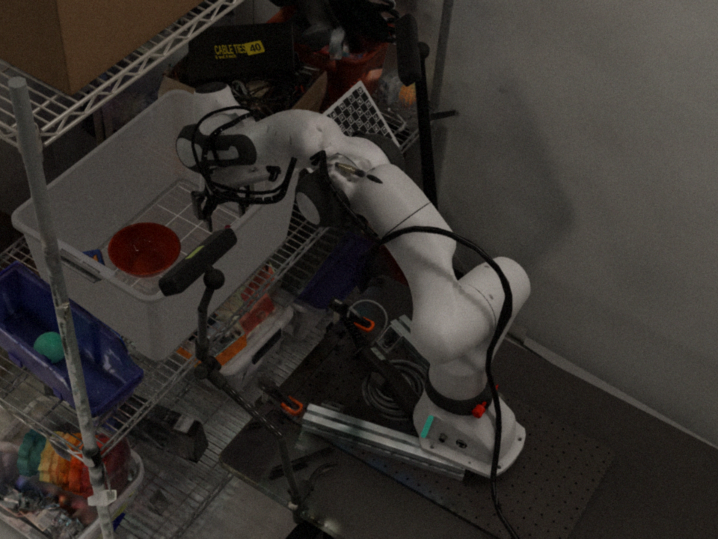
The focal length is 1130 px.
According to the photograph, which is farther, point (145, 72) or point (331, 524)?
point (331, 524)

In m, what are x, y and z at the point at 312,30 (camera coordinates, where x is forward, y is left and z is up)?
(2.794, 0.116, 0.591)

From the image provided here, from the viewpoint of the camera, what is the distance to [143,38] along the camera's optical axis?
177.2 centimetres

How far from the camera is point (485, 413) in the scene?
6.946 feet

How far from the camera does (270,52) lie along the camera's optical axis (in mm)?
2682

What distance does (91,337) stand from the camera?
2.323m

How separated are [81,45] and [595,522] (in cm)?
128.1

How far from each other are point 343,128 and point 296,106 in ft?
0.510

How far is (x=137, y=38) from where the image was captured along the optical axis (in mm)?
1760

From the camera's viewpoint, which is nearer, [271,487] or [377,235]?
[377,235]

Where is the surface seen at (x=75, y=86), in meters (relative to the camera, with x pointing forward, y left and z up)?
(1.682, 0.421, 0.271)

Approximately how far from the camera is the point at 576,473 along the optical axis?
7.252 ft

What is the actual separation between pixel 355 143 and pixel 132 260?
747 millimetres

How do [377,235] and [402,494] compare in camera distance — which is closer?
[377,235]

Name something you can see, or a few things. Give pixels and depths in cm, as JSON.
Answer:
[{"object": "red bowl", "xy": [139, 250], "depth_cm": 258.3}, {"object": "black box", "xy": [251, 56], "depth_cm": 268.0}]

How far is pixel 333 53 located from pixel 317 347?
81.1 centimetres

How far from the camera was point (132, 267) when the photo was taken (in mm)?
2547

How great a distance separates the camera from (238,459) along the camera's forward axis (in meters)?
2.196
